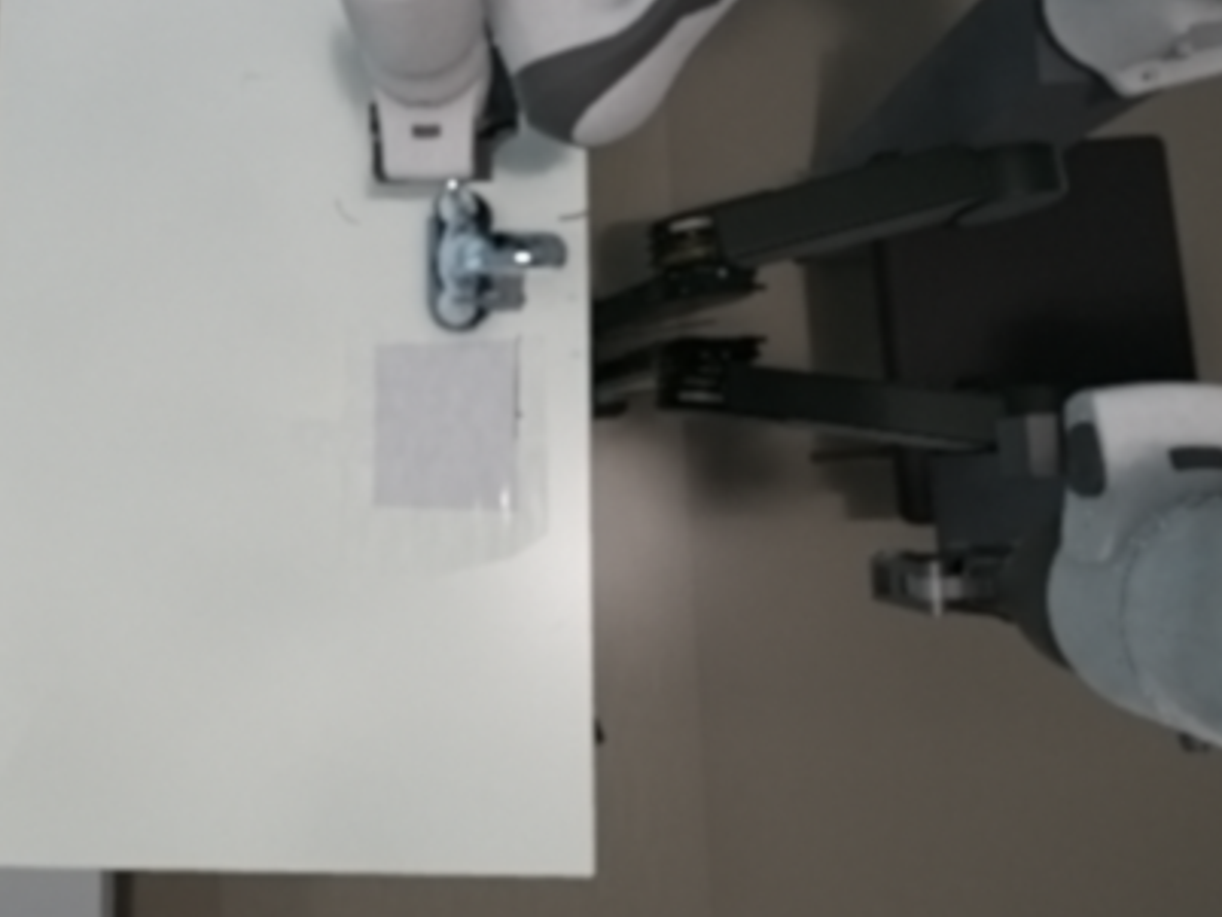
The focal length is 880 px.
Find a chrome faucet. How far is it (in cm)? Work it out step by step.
Position in the image: (479, 257)
Edge pixels: (447, 332), (500, 232)
Apparent size = √((500 − 447)² + (332 − 232)²) = 113 px
True size ≈ 11.1 cm
Depth = focal length × true size / apparent size = 880 × 11.1 / 113 = 86.4 cm
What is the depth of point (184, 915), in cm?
152.3
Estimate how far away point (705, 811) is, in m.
1.504
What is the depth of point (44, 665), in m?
0.846
